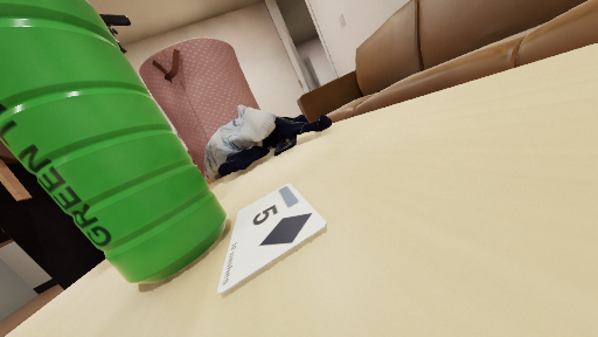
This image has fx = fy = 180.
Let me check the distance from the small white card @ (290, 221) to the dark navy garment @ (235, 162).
~332 mm.
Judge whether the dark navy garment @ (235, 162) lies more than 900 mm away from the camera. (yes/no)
No.
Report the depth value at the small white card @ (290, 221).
~88 mm.
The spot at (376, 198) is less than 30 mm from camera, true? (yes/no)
No.
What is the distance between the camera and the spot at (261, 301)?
~55 mm.
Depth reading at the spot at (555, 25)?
~322 mm.
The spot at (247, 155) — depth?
~418 mm.
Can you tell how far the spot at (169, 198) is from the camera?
~93 mm.
